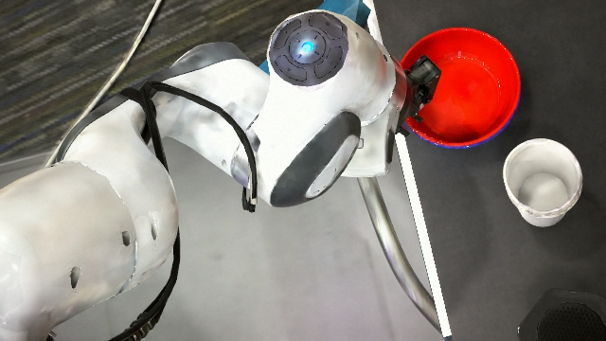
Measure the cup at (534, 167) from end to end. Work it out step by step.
Actual size ≈ 8.1 cm
Edges: (514, 147), (569, 203)
Size in pixels = √((569 - 514)² + (203 - 147)²) = 78 px
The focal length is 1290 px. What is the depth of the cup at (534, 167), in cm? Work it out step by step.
Distance from the camera = focal length · actual size / size in pixels = 1290 · 8.1 / 78 = 134.0 cm
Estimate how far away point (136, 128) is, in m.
1.053
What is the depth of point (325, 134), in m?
1.127
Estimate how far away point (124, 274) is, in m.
0.942
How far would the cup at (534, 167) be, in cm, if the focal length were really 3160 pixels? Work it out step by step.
Distance from the camera = focal length · actual size / size in pixels = 3160 · 8.1 / 78 = 328.2 cm
